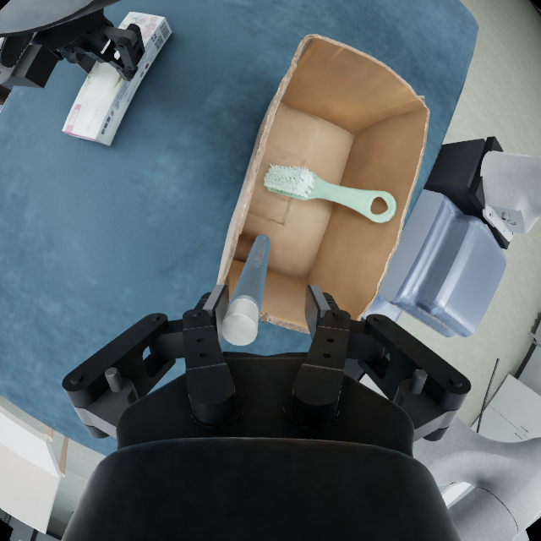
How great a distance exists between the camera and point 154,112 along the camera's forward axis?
0.272 meters

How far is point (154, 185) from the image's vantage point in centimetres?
29.8

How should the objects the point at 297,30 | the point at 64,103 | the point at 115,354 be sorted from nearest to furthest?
the point at 115,354, the point at 64,103, the point at 297,30

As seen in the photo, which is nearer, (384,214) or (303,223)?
(384,214)

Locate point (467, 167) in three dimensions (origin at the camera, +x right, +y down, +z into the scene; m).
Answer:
(0.413, -0.215, 0.401)

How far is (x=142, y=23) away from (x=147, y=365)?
0.390 m

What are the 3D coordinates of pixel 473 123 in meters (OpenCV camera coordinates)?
(1.363, -0.983, 1.155)

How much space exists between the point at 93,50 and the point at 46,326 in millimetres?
400

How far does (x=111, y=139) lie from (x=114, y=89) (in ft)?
0.225

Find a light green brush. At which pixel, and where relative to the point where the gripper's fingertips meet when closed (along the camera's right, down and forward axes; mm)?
[309, 189], offset (44, -106, 112)

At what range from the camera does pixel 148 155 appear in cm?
28.7

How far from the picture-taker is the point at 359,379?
44.2cm

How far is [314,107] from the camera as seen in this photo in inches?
10.93

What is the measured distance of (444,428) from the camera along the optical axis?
0.205ft

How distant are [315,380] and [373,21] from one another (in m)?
0.540

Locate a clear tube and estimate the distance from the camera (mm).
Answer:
[245, 286], 165 mm

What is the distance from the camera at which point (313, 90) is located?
0.778 feet

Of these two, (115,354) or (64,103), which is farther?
(64,103)

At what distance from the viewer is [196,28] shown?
0.245 m
